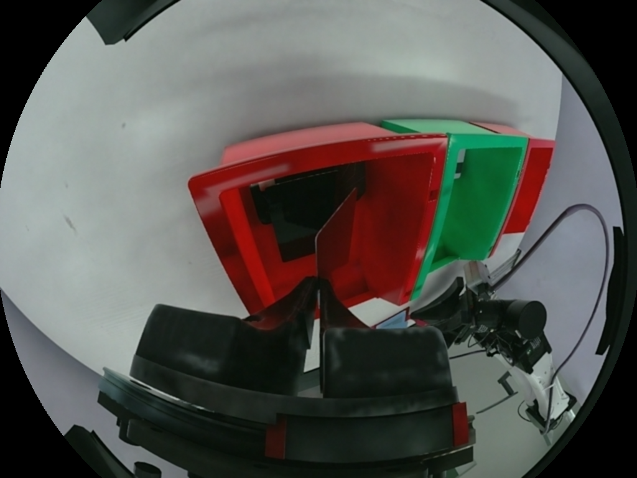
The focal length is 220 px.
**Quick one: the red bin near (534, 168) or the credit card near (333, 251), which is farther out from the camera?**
It would be the red bin.

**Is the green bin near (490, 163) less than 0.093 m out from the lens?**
No.

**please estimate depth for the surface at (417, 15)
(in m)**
I'd say 0.103 m.

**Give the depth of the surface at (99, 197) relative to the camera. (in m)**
Close to 0.109 m.

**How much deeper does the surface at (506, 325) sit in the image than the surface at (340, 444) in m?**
The surface at (506, 325) is farther by 0.213 m.

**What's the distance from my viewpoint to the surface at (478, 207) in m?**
Maybe 0.192 m.

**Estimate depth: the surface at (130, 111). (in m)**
About 0.091 m.

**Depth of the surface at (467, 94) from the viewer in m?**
0.161 m.

